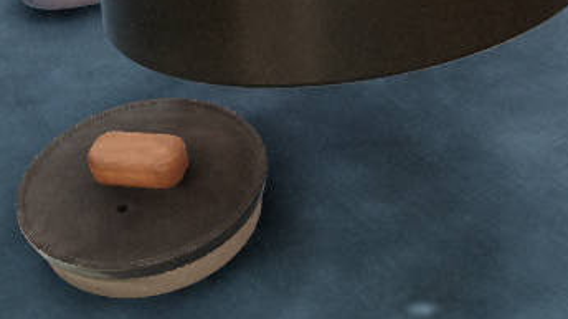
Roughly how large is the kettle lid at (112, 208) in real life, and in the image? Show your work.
True span: about 5.6 cm
Edges: (26, 238), (267, 157)
Apparent span = sqrt((267 - 26)^2 + (238 - 157)^2) = 254 px
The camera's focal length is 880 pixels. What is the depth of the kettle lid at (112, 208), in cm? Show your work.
Distance from the camera = focal length * true span / apparent span = 880 * 5.6 / 254 = 19.4 cm
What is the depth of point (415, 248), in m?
0.198
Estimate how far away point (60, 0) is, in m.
0.290
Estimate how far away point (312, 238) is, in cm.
20.4
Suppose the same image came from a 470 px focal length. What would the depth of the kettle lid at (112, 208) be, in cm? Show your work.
Distance from the camera = focal length * true span / apparent span = 470 * 5.6 / 254 = 10.4 cm
